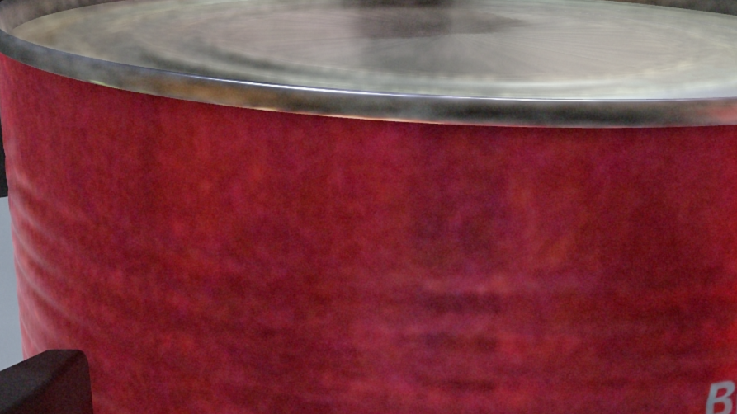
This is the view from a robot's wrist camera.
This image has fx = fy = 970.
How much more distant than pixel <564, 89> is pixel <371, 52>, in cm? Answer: 2
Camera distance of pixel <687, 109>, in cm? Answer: 10
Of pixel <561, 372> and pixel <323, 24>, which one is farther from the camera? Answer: pixel <323, 24>
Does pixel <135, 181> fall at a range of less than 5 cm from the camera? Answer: no
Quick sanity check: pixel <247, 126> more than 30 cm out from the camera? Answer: no
